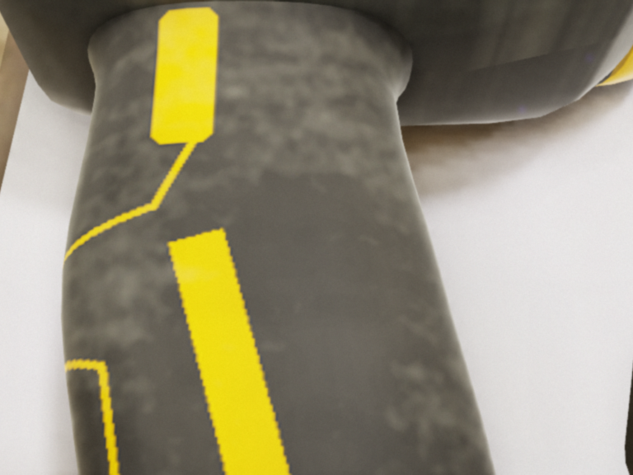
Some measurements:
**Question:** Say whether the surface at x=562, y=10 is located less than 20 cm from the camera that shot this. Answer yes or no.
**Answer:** yes

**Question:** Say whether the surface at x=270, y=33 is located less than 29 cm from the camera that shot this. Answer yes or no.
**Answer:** yes

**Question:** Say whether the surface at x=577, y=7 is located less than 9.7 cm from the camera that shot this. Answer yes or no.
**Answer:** no

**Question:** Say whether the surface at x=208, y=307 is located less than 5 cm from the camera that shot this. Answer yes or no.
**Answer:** no

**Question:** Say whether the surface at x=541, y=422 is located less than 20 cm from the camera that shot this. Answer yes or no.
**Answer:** yes

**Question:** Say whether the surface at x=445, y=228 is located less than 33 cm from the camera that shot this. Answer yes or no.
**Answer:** yes

